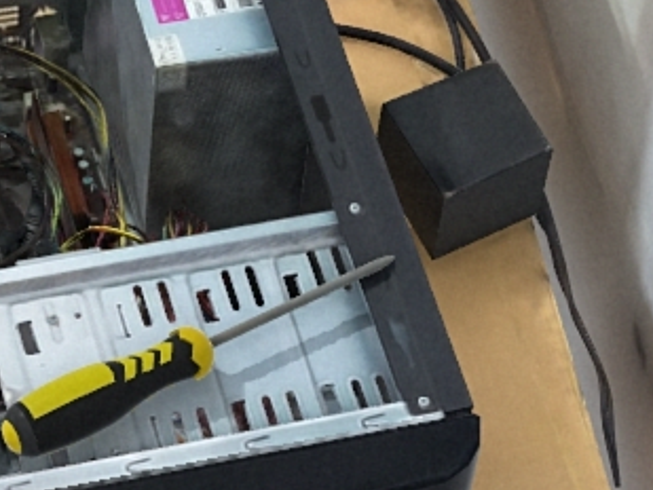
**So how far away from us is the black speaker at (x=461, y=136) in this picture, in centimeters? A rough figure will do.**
178

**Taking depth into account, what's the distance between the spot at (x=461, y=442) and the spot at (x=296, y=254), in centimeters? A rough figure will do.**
13

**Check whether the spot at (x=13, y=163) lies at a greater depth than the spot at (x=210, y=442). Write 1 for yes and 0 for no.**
1

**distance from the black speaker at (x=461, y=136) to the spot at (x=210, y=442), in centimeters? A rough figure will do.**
33

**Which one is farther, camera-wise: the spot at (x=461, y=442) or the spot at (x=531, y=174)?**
spot at (x=531, y=174)

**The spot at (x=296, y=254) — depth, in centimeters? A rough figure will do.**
160

